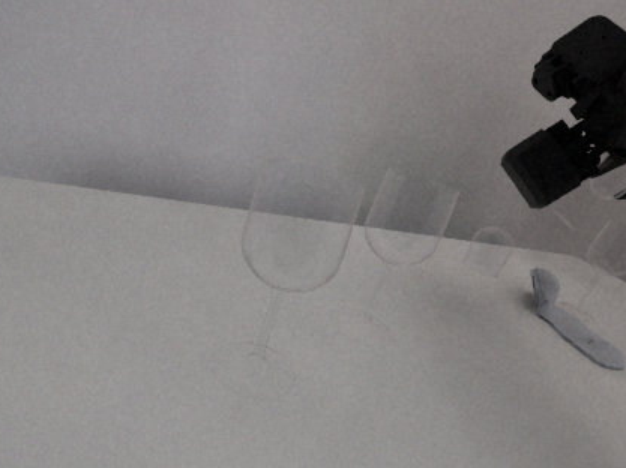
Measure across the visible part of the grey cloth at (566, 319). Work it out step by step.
Physical size: about 13.5 cm
Endpoints: (531, 280), (611, 370)
Size in pixels = sqrt((611 - 531)^2 + (370 - 280)^2) = 120 px
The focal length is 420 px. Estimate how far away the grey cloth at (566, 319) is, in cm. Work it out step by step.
Distance = focal length * physical size / size in pixels = 420 * 13.5 / 120 = 47.2 cm
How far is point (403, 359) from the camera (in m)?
0.343
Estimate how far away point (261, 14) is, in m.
0.614
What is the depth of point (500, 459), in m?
0.270
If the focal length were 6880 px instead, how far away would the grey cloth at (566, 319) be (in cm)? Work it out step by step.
Distance = focal length * physical size / size in pixels = 6880 * 13.5 / 120 = 774.0 cm
